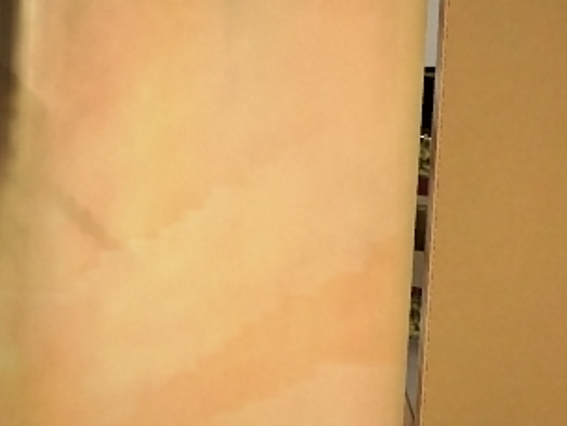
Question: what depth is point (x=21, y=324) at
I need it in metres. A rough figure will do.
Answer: 0.73 m.

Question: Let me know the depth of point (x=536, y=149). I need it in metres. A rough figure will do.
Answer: 0.72 m.

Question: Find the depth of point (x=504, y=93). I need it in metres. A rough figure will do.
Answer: 0.72 m.

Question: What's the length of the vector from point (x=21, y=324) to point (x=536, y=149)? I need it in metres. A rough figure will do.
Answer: 0.17 m.

